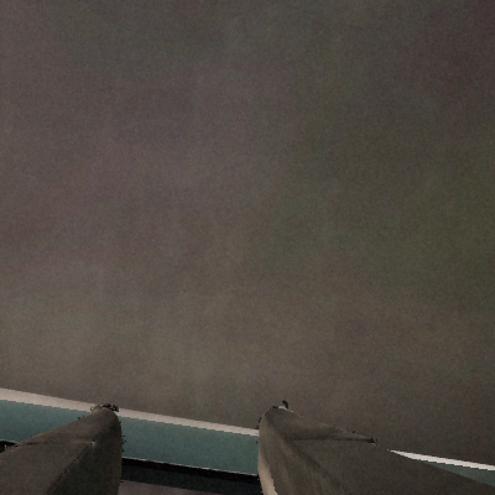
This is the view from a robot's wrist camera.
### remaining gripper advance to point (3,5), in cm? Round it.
Roughly 8 centimeters

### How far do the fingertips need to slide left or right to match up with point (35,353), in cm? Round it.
4 centimeters left

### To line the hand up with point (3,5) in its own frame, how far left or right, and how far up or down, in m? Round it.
0.04 meters left and 0.07 meters up

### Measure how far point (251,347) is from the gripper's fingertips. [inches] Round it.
Roughly 3 inches

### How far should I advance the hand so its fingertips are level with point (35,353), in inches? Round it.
Roughly 3 inches

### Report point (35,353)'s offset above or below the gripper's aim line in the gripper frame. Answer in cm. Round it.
2 centimeters down

